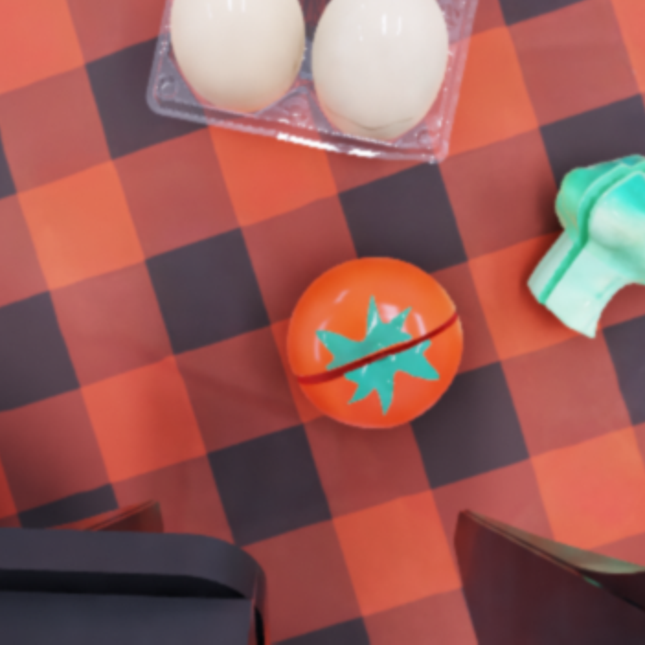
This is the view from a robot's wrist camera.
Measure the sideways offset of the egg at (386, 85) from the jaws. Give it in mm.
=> right by 20
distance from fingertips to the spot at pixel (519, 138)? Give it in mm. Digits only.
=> 169
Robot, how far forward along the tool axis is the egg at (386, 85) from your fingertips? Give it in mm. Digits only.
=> 89
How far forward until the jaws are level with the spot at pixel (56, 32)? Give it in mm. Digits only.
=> 160
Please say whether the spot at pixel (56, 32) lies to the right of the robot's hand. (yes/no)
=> No
